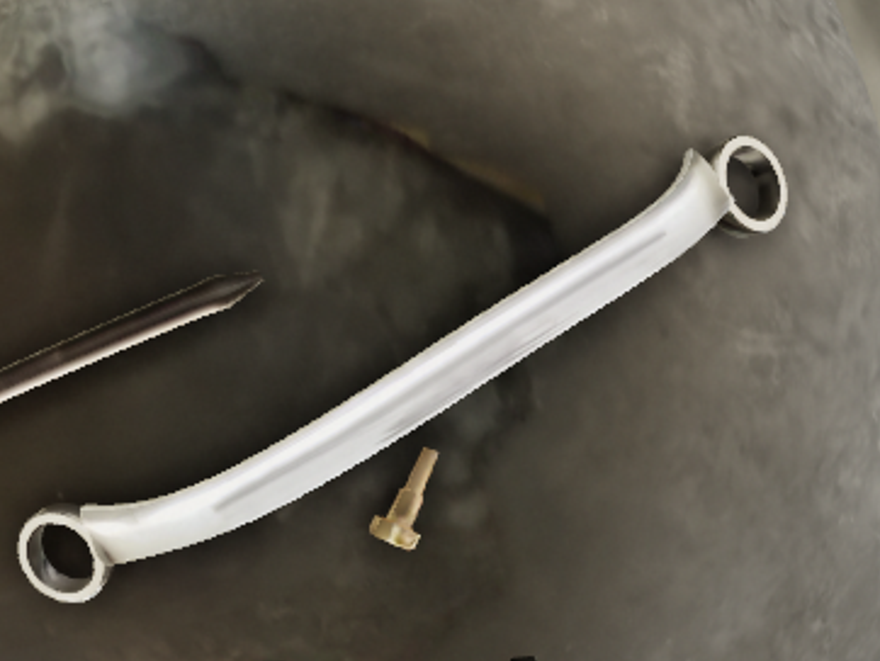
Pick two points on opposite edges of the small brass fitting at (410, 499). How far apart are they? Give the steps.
True size ≈ 2.5 cm
Opposite edges: (389, 541), (435, 450)
Size in the image = √((435 - 389)² + (541 - 450)²) = 102 px
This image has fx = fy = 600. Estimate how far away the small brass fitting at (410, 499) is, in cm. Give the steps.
Depth = focal length × true size / size in the image = 600 × 2.5 / 102 = 14.7 cm
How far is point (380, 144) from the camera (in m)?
0.15
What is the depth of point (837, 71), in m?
0.17
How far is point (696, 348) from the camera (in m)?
0.16
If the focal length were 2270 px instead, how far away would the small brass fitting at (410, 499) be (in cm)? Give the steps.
Depth = focal length × true size / size in the image = 2270 × 2.5 / 102 = 55.6 cm
